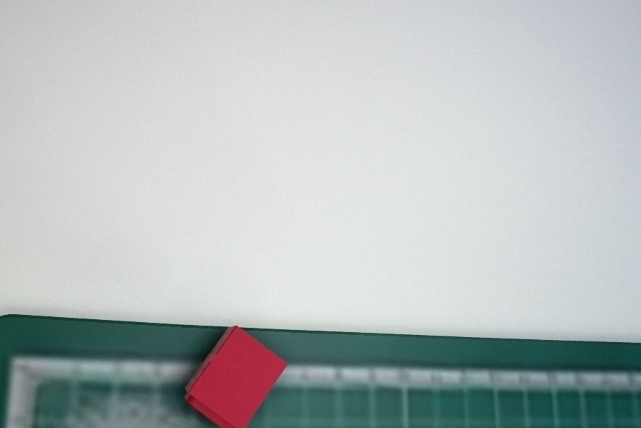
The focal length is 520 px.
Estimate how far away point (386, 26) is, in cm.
17.6
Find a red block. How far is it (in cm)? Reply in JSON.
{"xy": [239, 392], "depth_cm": 12.2}
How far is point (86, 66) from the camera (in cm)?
15.1
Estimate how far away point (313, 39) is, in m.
0.17
